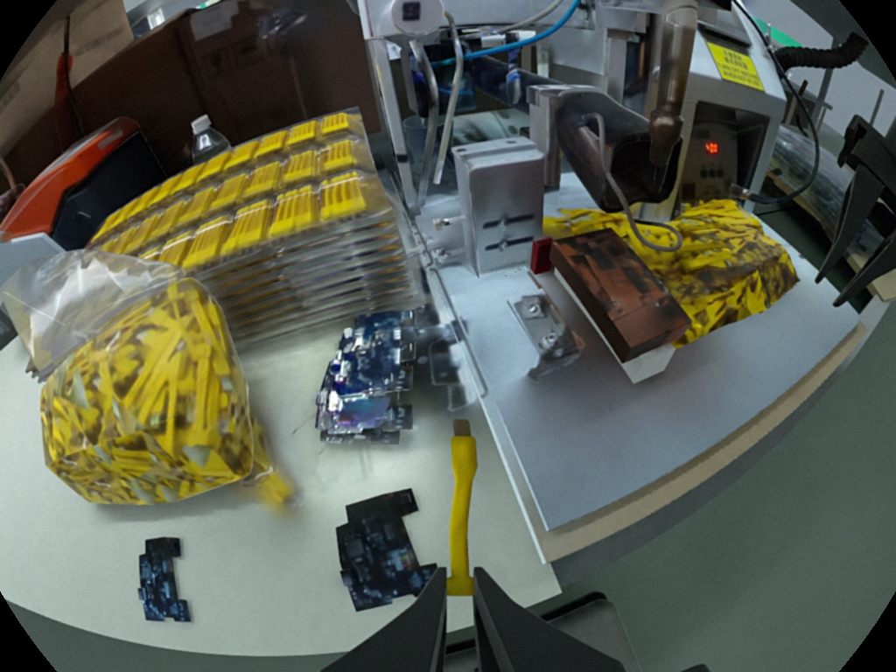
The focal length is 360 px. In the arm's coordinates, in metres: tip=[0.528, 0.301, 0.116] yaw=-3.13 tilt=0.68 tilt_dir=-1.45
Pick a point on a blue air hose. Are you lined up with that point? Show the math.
Blue air hose: at (535, 39)
Spot straight below the gripper: (466, 573)
Offset right in the image ≈ 0.062 m
Offset up in the image ≈ 0.258 m
Image right, in the arm's axes = (cos(yaw), sin(yaw)) = (cos(-3.13), sin(-3.13)) = (-1.000, -0.012)
Image up, in the arm's axes = (-sin(yaw), cos(yaw)) = (0.012, -1.000)
Move = offset right · image right + offset up · image up = 0.062 · (-1.000, -0.012) + 0.258 · (0.012, -1.000) = (-0.059, -0.259) m
Target = tip + move = (0.528, 0.301) + (-0.059, -0.259) = (0.469, 0.042) m
Distance to move = √((-0.059)² + (-0.259)²) = 0.266 m
Lined up (within 0.02 m)? 0.266 ≥ 0.02, so no
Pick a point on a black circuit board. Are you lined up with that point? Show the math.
Black circuit board: at (379, 562)
Spot straight below the gripper: (466, 573)
Offset right in the image ≈ -0.045 m
Offset up in the image ≈ 0.006 m
Image right, in the arm's axes = (cos(yaw), sin(yaw)) = (cos(-3.13), sin(-3.13)) = (-1.000, -0.012)
Image up, in the arm's axes = (-sin(yaw), cos(yaw)) = (0.012, -1.000)
Move = offset right · image right + offset up · image up = -0.045 · (-1.000, -0.012) + 0.006 · (0.012, -1.000) = (0.045, -0.005) m
Target = tip + move = (0.528, 0.301) + (0.045, -0.005) = (0.573, 0.296) m
Distance to move = √(0.045² + (-0.005)²) = 0.045 m
Lined up (within 0.02 m)? 0.045 ≥ 0.02, so no
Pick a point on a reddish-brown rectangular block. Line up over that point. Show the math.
Reddish-brown rectangular block: at (607, 269)
Spot straight below the gripper: (466, 573)
Offset right in the image ≈ 0.090 m
Offset up in the image ≈ 0.152 m
Image right, in the arm's axes = (cos(yaw), sin(yaw)) = (cos(-3.13), sin(-3.13)) = (-1.000, -0.012)
Image up, in the arm's axes = (-sin(yaw), cos(yaw)) = (0.012, -1.000)
Move = offset right · image right + offset up · image up = 0.090 · (-1.000, -0.012) + 0.152 · (0.012, -1.000) = (-0.088, -0.153) m
Target = tip + move = (0.528, 0.301) + (-0.088, -0.153) = (0.440, 0.148) m
Distance to move = √((-0.088)² + (-0.153)²) = 0.177 m
Already lined up (within 0.02 m)? 0.177 ≥ 0.02, so no
